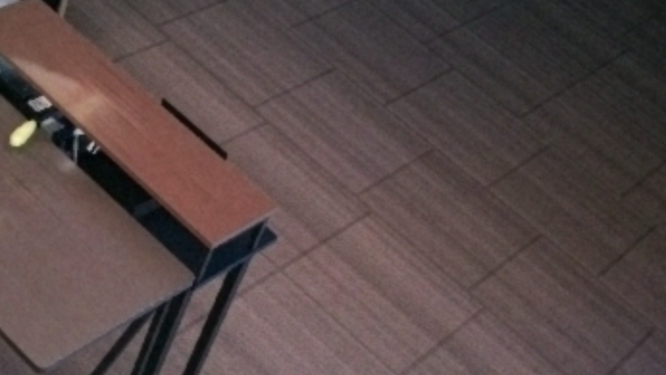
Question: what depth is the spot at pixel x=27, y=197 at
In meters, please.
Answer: 2.7 metres

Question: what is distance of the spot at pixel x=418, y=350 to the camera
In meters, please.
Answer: 3.8 metres

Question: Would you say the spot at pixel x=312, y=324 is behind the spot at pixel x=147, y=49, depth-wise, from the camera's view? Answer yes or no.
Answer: No

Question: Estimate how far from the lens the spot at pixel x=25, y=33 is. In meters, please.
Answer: 2.9 metres

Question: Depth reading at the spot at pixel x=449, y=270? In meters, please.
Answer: 4.2 metres

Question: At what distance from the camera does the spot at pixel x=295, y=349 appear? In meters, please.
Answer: 3.7 metres

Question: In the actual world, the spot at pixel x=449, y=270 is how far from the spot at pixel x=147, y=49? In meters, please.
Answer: 1.3 metres

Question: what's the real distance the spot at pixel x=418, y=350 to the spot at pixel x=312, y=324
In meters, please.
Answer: 0.3 metres

